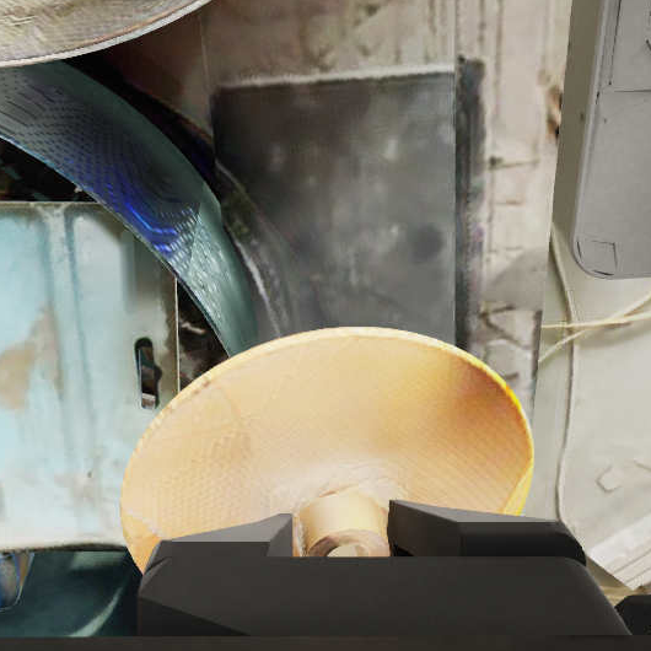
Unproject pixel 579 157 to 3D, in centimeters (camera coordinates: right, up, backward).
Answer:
(22.9, 15.1, -73.3)

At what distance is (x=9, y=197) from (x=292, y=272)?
4.56 inches

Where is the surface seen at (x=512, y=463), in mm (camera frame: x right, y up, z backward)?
(48, -36, -207)

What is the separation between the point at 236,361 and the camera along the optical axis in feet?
0.578

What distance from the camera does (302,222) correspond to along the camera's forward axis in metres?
0.320

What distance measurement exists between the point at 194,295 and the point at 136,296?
81 mm

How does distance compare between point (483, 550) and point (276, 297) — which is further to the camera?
point (276, 297)

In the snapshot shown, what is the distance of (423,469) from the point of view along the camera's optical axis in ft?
0.653

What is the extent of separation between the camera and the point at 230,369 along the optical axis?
17.6cm

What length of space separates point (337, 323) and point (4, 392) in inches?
5.63

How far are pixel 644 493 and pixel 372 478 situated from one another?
4.099 feet

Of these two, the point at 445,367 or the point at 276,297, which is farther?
the point at 276,297

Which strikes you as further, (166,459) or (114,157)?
(114,157)

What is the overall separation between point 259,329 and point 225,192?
0.216 ft

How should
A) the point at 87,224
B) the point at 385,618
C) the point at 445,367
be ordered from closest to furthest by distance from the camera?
the point at 385,618, the point at 445,367, the point at 87,224

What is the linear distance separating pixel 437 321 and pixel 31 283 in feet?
0.557

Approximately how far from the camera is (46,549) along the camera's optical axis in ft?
1.147

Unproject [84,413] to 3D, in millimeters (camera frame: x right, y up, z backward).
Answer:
(-102, -37, -334)

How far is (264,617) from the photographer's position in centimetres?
11.5

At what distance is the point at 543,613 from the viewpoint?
0.111 metres

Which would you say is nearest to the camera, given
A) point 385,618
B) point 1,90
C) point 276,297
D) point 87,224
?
point 385,618

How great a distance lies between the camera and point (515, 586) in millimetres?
119

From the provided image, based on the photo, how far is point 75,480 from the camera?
343 millimetres
